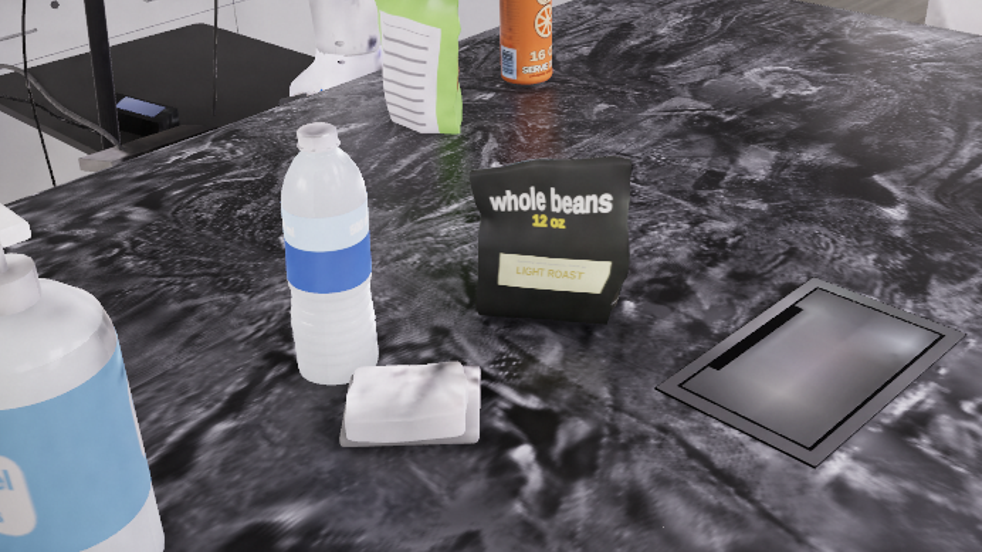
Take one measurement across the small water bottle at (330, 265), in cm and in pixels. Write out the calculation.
Real size ≈ 6.4 cm
Edge pixels: (286, 269), (371, 263)
Size in pixels = √((371 − 286)² + (269 − 263)²) = 85 px
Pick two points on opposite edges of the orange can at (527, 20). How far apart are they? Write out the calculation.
Real size ≈ 6.6 cm
Edge pixels: (499, 20), (552, 20)
Size in pixels = 552 − 499 = 53 px
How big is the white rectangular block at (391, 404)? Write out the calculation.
Real size ≈ 9.9 cm
Edge pixels: (344, 406), (479, 402)
Size in pixels = √((479 − 344)² + (406 − 402)²) = 135 px
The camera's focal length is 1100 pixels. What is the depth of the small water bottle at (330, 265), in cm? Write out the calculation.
Distance = focal length × real size ÷ size in pixels = 1100 × 6.4 ÷ 85 = 82.8 cm
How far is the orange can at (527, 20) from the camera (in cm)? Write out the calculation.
Distance = focal length × real size ÷ size in pixels = 1100 × 6.6 ÷ 53 = 137.0 cm
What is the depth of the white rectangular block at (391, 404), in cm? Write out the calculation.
Distance = focal length × real size ÷ size in pixels = 1100 × 9.9 ÷ 135 = 80.7 cm
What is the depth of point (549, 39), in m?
1.391
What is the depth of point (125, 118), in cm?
194.3
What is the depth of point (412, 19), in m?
1.240
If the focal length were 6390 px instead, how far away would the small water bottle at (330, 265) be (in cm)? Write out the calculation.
Distance = focal length × real size ÷ size in pixels = 6390 × 6.4 ÷ 85 = 481.1 cm
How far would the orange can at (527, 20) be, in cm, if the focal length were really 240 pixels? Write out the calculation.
Distance = focal length × real size ÷ size in pixels = 240 × 6.6 ÷ 53 = 29.9 cm
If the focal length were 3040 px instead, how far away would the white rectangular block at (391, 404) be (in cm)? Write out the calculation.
Distance = focal length × real size ÷ size in pixels = 3040 × 9.9 ÷ 135 = 222.9 cm
